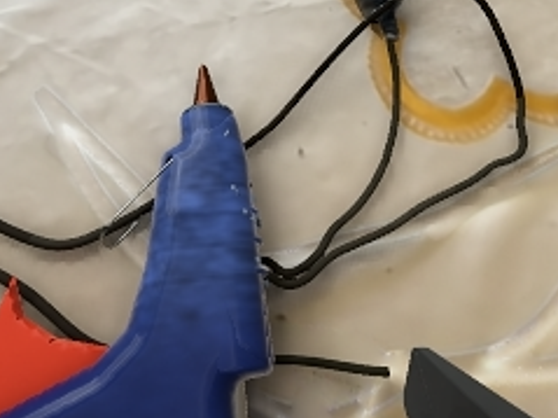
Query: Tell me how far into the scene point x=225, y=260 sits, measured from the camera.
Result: about 19.9 cm
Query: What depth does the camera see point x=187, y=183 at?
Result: about 20.5 cm
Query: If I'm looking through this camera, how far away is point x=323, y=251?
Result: about 23.7 cm
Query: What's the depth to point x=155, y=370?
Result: about 18.6 cm
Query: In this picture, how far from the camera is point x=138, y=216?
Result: about 22.7 cm
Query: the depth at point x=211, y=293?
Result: about 19.5 cm
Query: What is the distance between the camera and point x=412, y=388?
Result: about 11.4 cm
